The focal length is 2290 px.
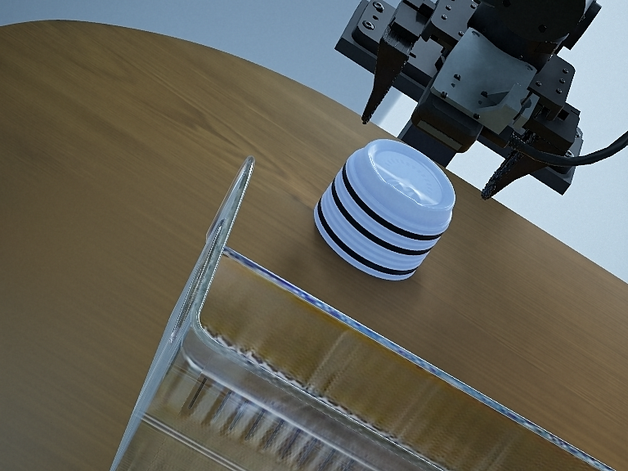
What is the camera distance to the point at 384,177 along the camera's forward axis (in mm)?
1535

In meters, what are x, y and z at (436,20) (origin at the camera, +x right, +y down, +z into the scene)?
(0.078, -0.137, 1.460)

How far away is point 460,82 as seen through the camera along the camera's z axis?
1.417m

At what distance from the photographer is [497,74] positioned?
1.430m

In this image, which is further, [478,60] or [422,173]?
[422,173]

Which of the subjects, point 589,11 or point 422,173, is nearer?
point 422,173

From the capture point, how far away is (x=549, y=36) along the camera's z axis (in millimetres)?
1366

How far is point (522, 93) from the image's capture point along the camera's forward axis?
1.400 m

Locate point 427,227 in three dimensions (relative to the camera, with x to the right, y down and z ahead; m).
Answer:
(0.076, -0.005, 1.533)

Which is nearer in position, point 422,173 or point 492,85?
point 492,85

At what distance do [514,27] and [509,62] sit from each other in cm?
7.8

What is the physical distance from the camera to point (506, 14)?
1.369 metres

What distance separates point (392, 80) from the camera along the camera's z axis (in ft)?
4.875

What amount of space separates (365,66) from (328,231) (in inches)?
9.59

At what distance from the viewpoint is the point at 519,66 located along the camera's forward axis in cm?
145.0

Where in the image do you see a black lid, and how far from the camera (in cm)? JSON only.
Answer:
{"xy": [356, 256], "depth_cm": 154.3}

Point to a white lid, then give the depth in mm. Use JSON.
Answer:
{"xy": [399, 261], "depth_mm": 1547}

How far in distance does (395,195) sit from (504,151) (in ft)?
0.863
